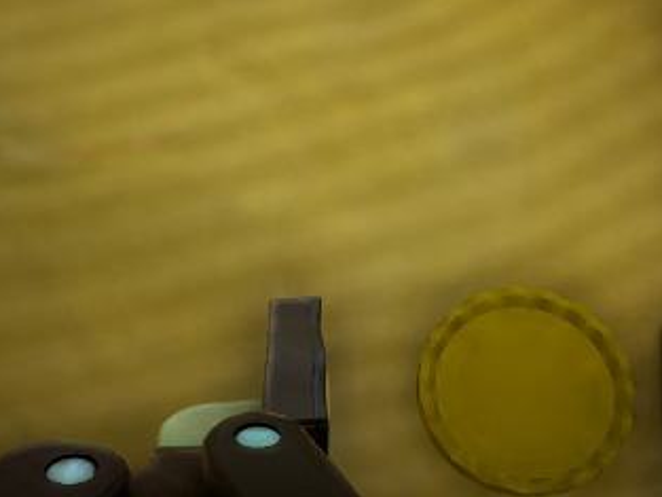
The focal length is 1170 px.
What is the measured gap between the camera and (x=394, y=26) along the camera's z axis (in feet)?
0.634

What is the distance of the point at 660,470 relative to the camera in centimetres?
17.0

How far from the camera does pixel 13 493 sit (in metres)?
0.109

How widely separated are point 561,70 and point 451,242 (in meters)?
0.034

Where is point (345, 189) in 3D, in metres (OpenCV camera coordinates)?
(0.002, -0.009, 0.181)

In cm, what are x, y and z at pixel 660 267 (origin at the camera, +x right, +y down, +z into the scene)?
(5.1, 0.3, 18.2)

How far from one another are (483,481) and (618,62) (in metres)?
0.071

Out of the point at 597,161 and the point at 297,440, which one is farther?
the point at 597,161

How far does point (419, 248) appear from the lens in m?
0.182

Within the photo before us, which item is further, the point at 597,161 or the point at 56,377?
the point at 597,161

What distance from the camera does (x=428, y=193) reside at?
183mm

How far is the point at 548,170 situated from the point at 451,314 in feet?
0.101

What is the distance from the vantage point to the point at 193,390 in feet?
0.551

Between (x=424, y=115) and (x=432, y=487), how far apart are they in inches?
2.27

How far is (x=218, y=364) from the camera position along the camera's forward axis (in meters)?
0.170

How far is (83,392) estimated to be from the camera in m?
0.163

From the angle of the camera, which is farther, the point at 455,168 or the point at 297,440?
the point at 455,168
